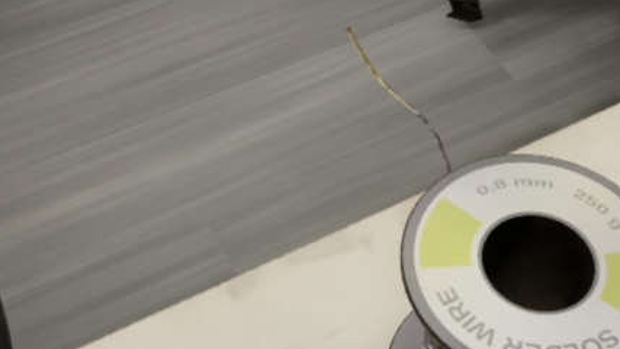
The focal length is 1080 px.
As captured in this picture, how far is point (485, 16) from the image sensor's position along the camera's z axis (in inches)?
64.60

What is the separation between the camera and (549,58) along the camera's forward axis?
1591 millimetres

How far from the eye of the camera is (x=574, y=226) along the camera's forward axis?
221mm

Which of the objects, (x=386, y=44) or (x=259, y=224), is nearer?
(x=259, y=224)

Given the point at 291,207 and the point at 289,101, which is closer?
the point at 291,207

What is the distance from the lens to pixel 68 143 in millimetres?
1480

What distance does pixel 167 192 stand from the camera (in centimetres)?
143.4

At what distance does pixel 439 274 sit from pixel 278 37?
4.633 ft

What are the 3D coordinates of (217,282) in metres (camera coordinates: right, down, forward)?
(-0.115, 0.135, 1.354)

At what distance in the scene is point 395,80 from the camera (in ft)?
5.12

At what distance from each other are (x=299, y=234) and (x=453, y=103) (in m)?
0.31

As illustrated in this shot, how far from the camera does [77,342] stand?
4.272 feet

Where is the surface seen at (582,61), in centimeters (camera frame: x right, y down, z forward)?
(40.4, -16.6, 158.9)

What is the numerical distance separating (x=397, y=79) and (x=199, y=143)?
303 millimetres

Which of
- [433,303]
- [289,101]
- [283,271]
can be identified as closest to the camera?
[433,303]

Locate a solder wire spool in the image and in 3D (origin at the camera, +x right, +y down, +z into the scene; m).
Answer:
(497,297), at (0.037, 0.024, 0.211)

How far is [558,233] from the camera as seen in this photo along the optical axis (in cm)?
22.5

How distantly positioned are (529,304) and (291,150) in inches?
48.60
